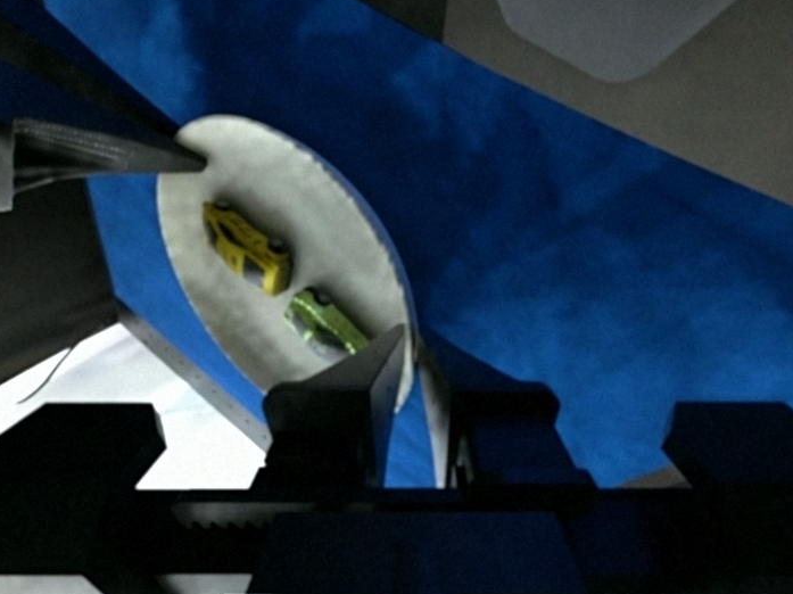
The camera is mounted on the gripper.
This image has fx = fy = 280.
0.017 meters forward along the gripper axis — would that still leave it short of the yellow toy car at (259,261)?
Yes.
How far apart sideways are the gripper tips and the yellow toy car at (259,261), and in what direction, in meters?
0.089 meters to the left.
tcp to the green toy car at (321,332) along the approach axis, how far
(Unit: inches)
0.5 inches.
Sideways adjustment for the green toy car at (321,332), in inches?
2.1 inches to the left.
